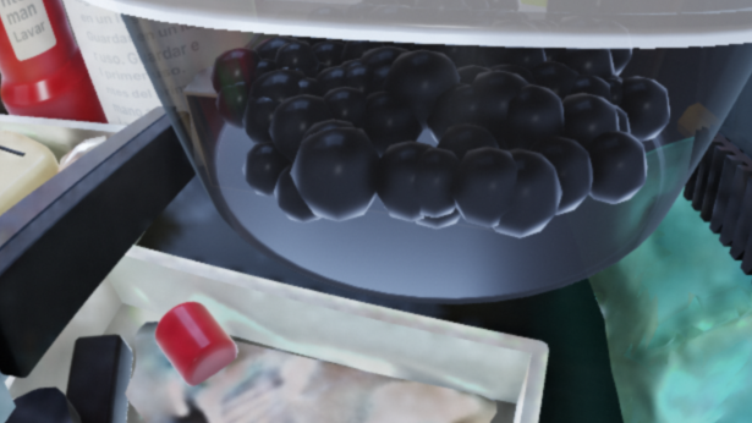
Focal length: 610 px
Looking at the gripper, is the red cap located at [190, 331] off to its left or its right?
The red cap located at [190, 331]? left.

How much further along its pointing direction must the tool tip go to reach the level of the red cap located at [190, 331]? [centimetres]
The red cap located at [190, 331]: 2.3 cm.

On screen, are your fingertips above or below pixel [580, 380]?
In the photo, the fingertips are above pixel [580, 380].

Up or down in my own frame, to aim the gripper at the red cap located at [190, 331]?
You'd move down.

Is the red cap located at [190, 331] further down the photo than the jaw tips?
Yes.

